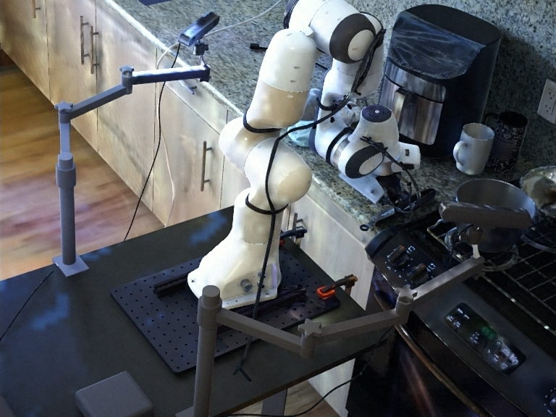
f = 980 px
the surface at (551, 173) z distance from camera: 8.6 feet
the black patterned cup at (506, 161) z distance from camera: 9.0 feet
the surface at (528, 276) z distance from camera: 7.9 feet
